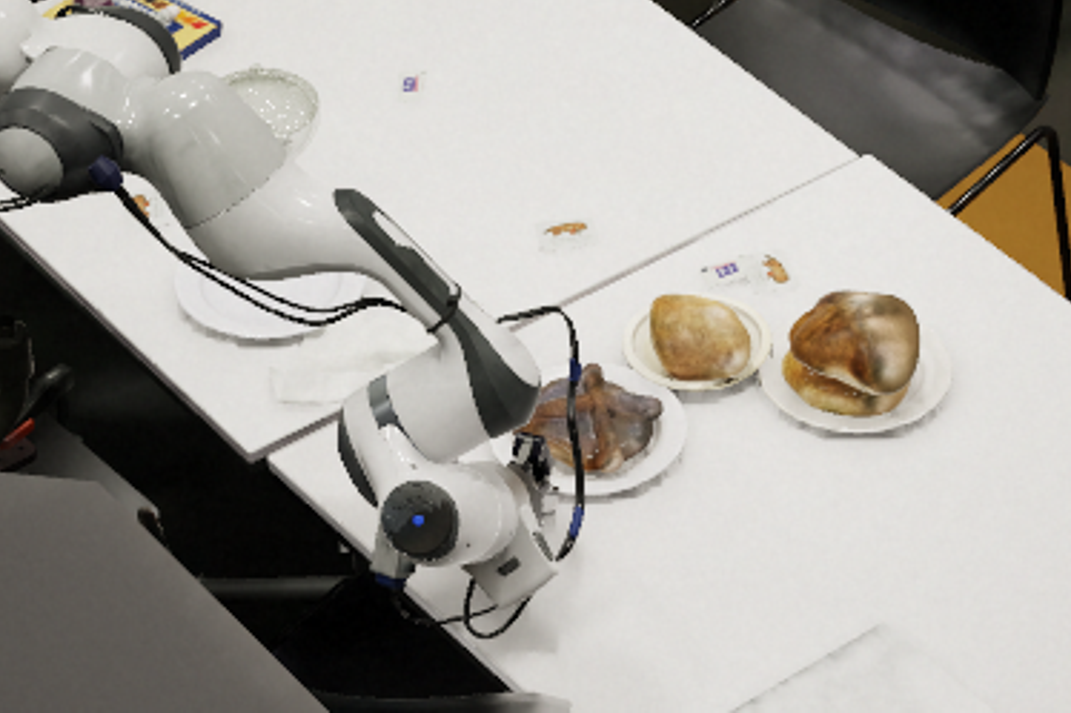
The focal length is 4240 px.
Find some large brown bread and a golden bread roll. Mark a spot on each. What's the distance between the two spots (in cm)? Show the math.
Large brown bread: at (866, 359), depth ≈ 400.6 cm
Golden bread roll: at (705, 342), depth ≈ 405.5 cm
Offset in the image plane ≈ 15.3 cm
Depth offset = 405.5 - 400.6 = 4.9 cm
Total distance = √(offset in the image plane² + depth offset²) = √(15.3² + 4.9²) = 16.1 cm
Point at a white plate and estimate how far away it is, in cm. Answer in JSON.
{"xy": [934, 376], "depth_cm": 409.6}
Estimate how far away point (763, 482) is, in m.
3.985
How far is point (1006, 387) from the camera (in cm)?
409.8
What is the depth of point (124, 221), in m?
4.288
